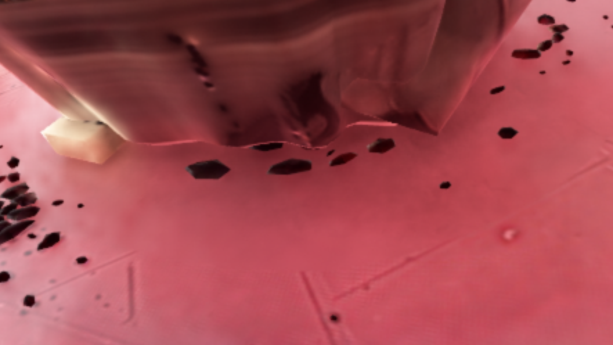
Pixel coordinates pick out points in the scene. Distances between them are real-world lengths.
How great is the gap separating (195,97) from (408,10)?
0.069 metres

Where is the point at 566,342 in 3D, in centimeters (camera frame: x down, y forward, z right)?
(3.3, 9.2, 5.1)

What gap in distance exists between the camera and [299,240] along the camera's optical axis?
13.5cm

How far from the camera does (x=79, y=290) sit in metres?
0.145

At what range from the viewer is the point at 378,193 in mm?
139

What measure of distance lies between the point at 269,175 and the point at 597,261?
9.8 centimetres

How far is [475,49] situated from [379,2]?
37 mm

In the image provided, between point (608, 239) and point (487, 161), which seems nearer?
point (608, 239)

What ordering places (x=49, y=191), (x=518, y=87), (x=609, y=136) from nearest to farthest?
(x=609, y=136) → (x=518, y=87) → (x=49, y=191)

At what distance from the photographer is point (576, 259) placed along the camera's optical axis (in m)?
0.105

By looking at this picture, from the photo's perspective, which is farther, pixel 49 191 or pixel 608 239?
pixel 49 191

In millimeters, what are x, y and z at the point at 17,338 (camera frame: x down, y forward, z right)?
(43, 138, -75)

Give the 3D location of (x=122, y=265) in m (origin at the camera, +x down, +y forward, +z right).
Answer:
(0.026, 0.148, -0.052)

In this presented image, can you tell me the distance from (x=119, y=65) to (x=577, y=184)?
135mm

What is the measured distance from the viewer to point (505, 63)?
171 mm

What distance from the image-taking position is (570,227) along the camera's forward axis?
0.365 ft

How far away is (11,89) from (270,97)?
211mm

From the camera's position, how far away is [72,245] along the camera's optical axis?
0.162 meters

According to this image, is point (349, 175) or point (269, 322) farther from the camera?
point (349, 175)

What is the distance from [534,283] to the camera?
104mm

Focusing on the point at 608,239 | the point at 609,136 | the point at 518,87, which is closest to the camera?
the point at 608,239

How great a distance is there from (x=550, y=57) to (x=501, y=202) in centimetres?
7.6

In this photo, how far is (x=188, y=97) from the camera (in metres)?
0.151
